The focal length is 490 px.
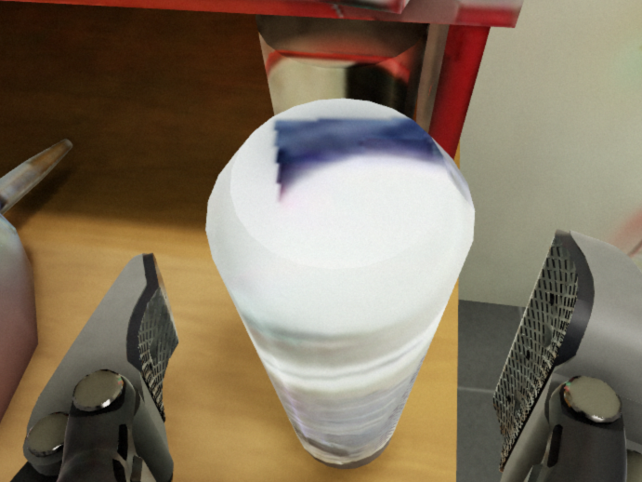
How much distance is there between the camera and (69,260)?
1.049ft

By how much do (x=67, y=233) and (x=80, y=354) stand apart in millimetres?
266

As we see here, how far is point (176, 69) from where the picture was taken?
416 millimetres

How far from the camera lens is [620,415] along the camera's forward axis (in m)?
0.07

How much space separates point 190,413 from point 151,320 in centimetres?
17.5

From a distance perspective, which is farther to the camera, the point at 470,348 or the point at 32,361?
the point at 470,348

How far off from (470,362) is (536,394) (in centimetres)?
107.8

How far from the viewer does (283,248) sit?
0.08 meters

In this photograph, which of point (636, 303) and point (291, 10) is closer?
point (636, 303)

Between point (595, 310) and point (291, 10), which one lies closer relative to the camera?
point (595, 310)

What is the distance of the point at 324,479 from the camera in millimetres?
243

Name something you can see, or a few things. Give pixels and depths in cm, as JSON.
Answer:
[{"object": "tall white tube", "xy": [335, 333], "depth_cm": 8.5}]

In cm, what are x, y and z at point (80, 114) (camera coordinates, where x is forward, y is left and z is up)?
(39.2, 19.2, 10.1)

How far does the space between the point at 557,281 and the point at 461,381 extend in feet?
3.49

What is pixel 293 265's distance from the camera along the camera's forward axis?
81mm

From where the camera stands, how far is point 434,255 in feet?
0.28

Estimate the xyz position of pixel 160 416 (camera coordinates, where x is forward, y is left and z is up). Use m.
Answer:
(0.104, 0.034, -0.038)

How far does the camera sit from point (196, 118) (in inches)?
15.11
